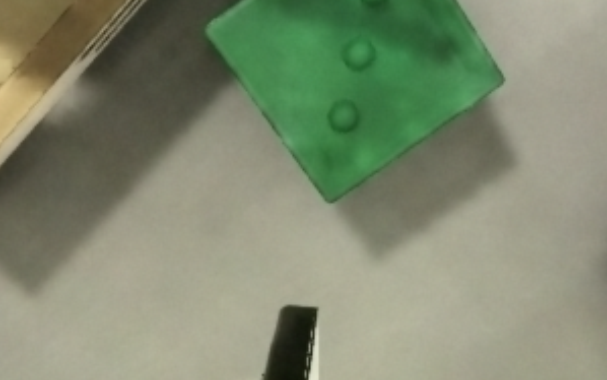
Question: How far away from the viewer does the green cube at (342,49) sit? I need it in mm.
Answer: It's roughly 224 mm from the lens.

Question: From where this photo was taken, how far away is the point at (579,147)? I need it in mm.
Answer: That's 285 mm.

Question: Estimate how far the point at (59,240) lies from the green cube at (342,49) in the physical scene. I need it in mm.
Answer: 119 mm or so.

Question: The point at (354,70) or the point at (545,39): which one is nearer the camera?
Answer: Should be the point at (354,70).

Question: Check whether the distance from the camera to the point at (161,72) exceeds 410 mm. (yes/no)
Answer: no

Question: please estimate depth for the point at (250,86)
I need it in mm.
Answer: That's 224 mm.

Question: Depth to the point at (59,240), please. I need it in mm.
Answer: I'd estimate 289 mm.

